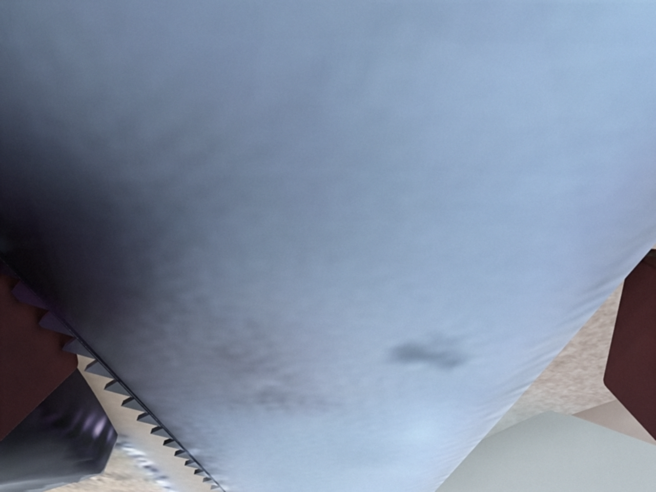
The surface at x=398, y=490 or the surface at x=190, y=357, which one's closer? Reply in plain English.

Of the surface at x=190, y=357 and the surface at x=398, y=490, the shallower in depth is the surface at x=190, y=357.

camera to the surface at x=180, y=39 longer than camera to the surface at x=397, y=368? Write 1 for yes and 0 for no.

0

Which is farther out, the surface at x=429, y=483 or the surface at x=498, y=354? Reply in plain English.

Between the surface at x=498, y=354 and the surface at x=429, y=483, the one that lies farther from the camera is the surface at x=429, y=483.

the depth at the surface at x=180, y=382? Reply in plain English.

The surface at x=180, y=382 lies at roughly 0.083 m from the camera.

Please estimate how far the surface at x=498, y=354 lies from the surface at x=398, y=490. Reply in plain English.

Going straight from the surface at x=498, y=354 to the surface at x=398, y=490 covers 0.070 m.

